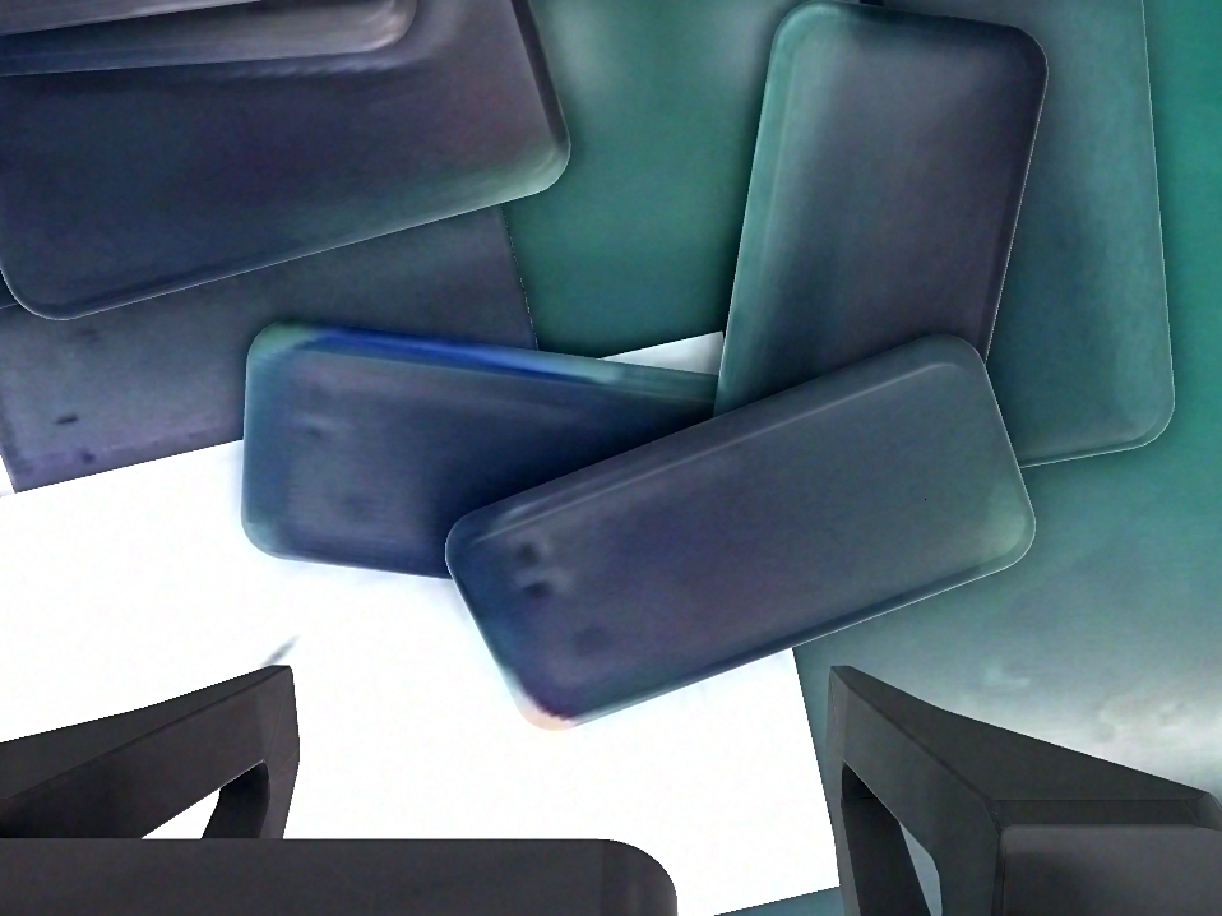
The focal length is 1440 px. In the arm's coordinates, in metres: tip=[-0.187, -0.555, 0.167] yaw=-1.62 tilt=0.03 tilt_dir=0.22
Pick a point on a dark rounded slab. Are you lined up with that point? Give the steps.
Dark rounded slab: at (744, 570)
Going straight down, the gripper lands at: (602, 416)
Offset right in the picture ≈ 0.031 m
Offset up in the picture ≈ -0.031 m
Picture right, in the arm's axes = (cos(yaw), sin(yaw)) = (cos(-1.62), sin(-1.62)) = (-0.049, -0.999)
Picture up, in the arm's axes = (-sin(yaw), cos(yaw)) = (0.999, -0.049)
Move = offset right × picture right + offset up × picture up = 0.031 × (-0.049, -0.999) + (-0.031) × (0.999, -0.049) = (-0.032, -0.029) m
New position = tip + move = (-0.187, -0.555) + (-0.032, -0.029) = (-0.219, -0.584) m
Distance to move = √((-0.032)² + (-0.029)²) = 0.043 m
Lined up (within 0.02 m)? 0.043 ≥ 0.02, so no
